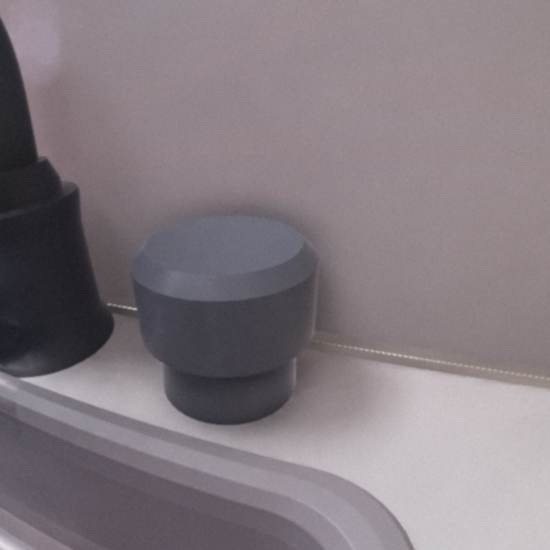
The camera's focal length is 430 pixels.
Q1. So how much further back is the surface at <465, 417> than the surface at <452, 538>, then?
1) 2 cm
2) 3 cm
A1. 2

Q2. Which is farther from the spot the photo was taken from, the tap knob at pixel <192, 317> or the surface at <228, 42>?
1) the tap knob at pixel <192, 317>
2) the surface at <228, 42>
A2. 2

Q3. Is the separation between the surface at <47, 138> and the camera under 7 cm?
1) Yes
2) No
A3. 2

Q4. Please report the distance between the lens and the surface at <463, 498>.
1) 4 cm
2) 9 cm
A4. 2

